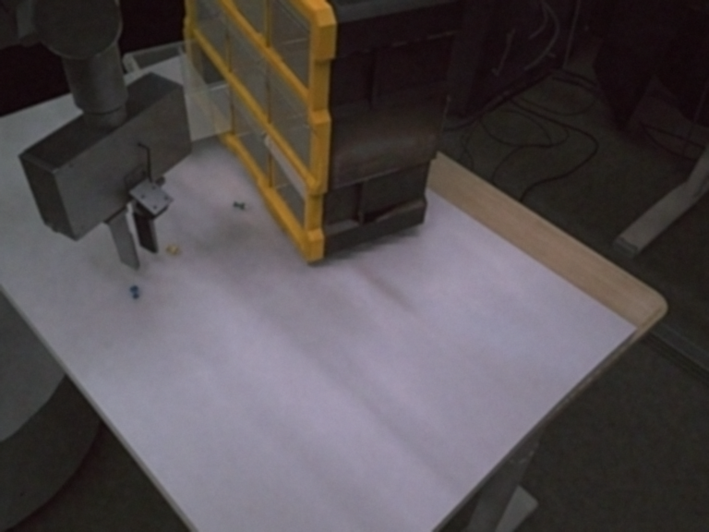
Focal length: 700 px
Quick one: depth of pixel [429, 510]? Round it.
Roughly 62 centimeters
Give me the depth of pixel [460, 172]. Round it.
Roughly 100 centimeters
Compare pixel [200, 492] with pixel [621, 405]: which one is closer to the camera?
Pixel [200, 492]
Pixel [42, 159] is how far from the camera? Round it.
Roughly 60 centimeters
